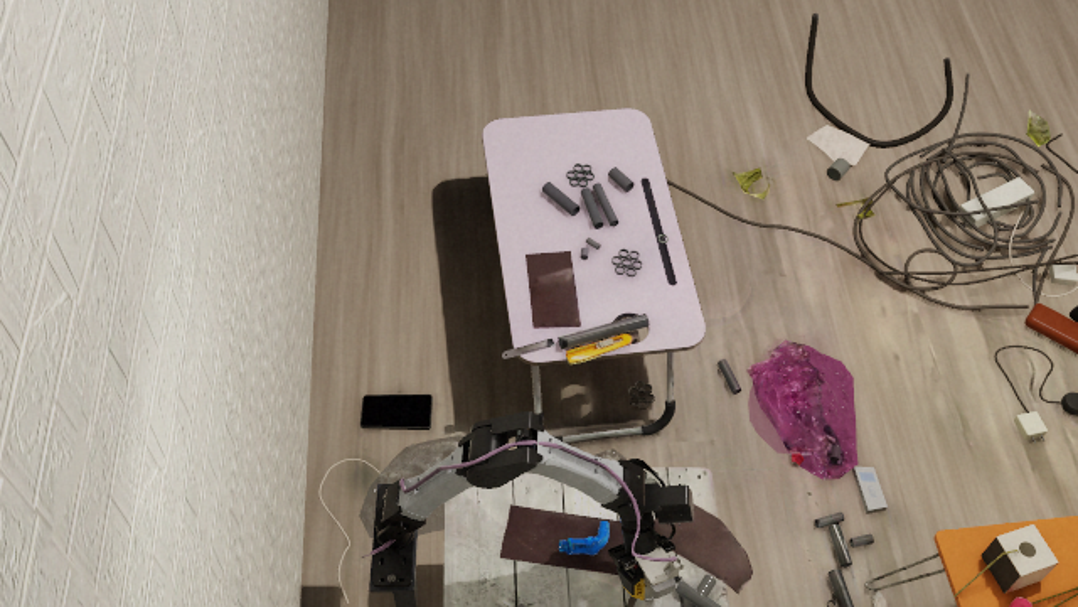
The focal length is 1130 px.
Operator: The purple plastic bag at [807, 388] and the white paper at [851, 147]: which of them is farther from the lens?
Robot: The white paper.
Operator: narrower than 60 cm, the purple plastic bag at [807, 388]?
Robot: Yes.
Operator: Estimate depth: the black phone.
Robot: 259 cm.
